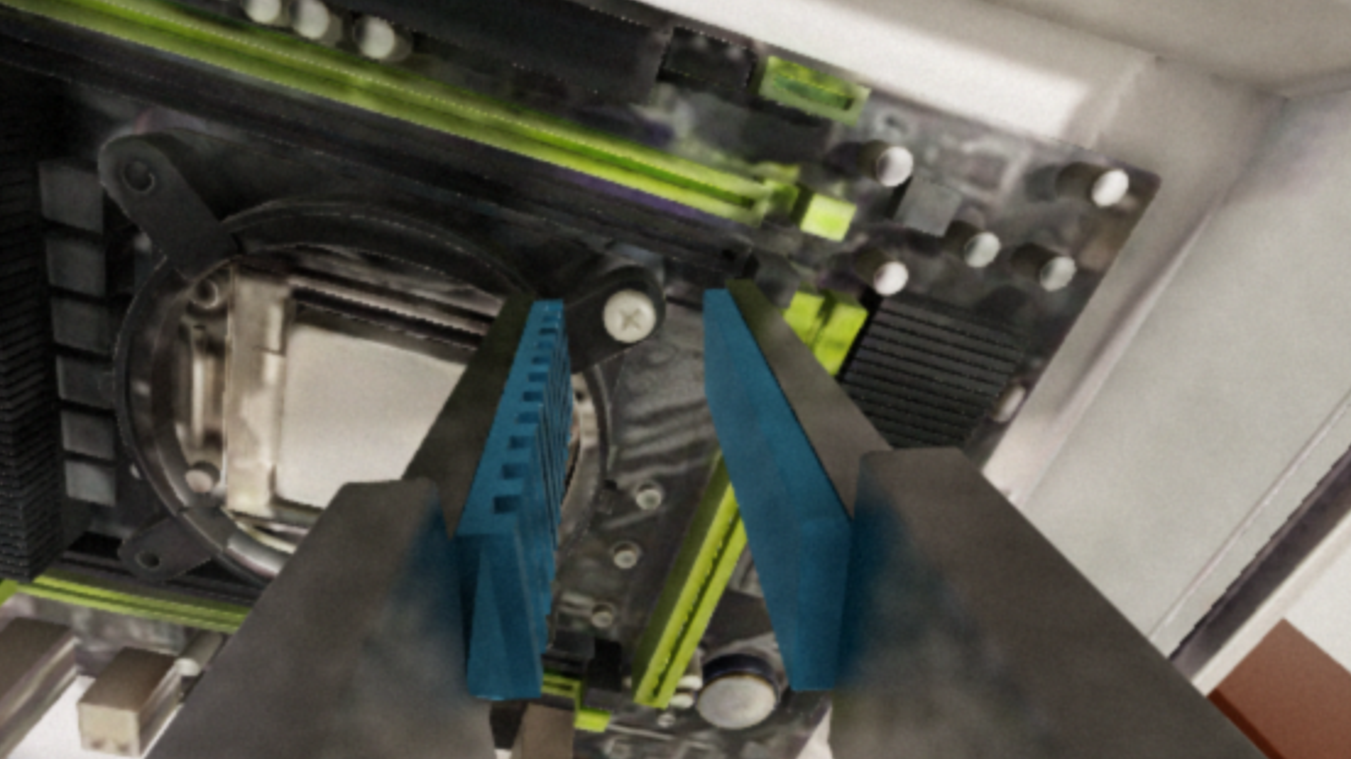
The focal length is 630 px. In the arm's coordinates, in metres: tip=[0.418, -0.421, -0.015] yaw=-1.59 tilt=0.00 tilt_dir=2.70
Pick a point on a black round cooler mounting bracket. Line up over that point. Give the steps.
Black round cooler mounting bracket: at (199, 238)
Going straight down, the gripper lands at: (630, 310)
Gap right in the image ≈ -0.067 m
Gap up in the image ≈ 0.015 m
Image right, in the arm's axes = (cos(yaw), sin(yaw)) = (cos(-1.59), sin(-1.59)) = (-0.019, -1.000)
Image up, in the arm's axes = (-sin(yaw), cos(yaw)) = (1.000, -0.019)
Move = gap right · image right + gap up · image up = -0.067 · (-0.019, -1.000) + 0.015 · (1.000, -0.019) = (0.016, 0.067) m
Goal = tip + move = (0.418, -0.421) + (0.016, 0.067) = (0.434, -0.354) m
Length of the move = √(0.016² + 0.067²) = 0.069 m
Lined up before the move (within 0.02 m)? 0.069 ≥ 0.02, so no
